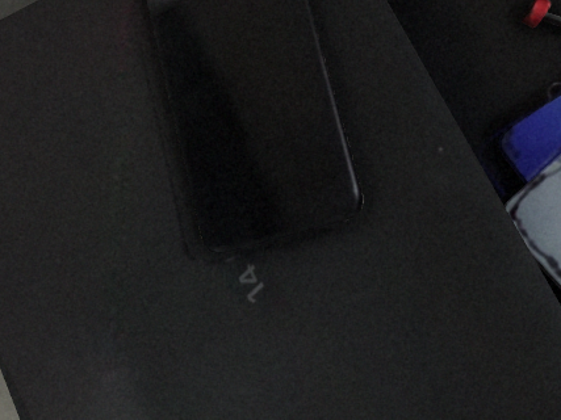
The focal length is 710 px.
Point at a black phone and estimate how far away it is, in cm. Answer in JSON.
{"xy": [235, 125], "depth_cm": 32.9}
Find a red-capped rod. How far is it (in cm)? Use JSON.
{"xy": [538, 9], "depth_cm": 36.3}
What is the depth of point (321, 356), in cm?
31.8
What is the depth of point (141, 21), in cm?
35.1
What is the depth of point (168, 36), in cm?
33.8
